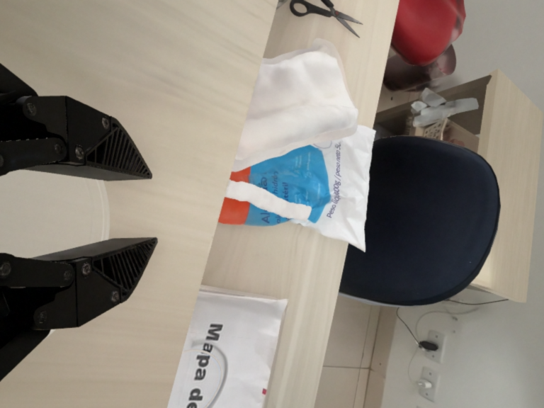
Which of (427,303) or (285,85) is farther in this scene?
(427,303)

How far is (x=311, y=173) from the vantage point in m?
0.568

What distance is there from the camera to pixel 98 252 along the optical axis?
0.139m

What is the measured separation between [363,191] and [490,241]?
25.4 centimetres

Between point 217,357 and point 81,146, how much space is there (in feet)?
1.338

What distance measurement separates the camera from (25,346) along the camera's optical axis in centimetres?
10.2

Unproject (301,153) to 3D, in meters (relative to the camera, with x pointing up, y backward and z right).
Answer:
(0.087, -0.564, 0.050)

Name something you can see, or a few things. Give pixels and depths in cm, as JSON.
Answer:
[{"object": "black handled scissors", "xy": [328, 13], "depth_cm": 60.5}, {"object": "white cotton strip", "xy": [234, 192], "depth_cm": 47.4}]

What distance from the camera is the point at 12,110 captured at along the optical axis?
0.100 m

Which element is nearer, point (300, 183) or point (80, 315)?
point (80, 315)

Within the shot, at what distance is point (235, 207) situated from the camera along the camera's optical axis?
0.499 m

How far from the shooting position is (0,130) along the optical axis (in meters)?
0.109

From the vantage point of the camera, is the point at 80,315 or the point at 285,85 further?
the point at 285,85

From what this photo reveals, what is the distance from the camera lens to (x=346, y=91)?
22.67 inches

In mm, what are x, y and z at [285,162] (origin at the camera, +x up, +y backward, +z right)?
(69, -548, 22)

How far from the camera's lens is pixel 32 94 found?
0.111 meters

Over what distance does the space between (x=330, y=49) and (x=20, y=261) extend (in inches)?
22.67

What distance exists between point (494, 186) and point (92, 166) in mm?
728
